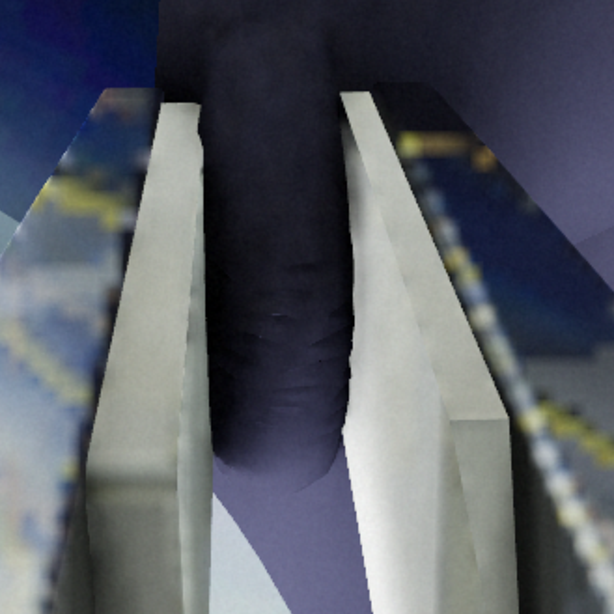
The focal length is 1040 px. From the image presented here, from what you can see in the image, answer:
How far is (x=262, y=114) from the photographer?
0.060 metres

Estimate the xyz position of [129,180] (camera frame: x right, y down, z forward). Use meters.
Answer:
(-0.010, -0.007, 0.055)

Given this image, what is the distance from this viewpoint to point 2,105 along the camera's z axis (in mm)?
261

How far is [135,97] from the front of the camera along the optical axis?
0.224 ft

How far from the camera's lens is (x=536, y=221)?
50 millimetres

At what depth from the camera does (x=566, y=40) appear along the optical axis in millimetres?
94

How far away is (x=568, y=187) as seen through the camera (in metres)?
0.102

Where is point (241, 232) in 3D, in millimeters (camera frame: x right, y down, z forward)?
(-4, -4, 60)

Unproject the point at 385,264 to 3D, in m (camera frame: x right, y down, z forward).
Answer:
(0.004, -0.002, 0.051)

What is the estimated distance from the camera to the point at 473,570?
1.45 inches

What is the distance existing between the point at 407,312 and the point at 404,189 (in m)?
0.012

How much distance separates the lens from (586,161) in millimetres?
102

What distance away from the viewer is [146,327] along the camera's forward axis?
4.3 cm
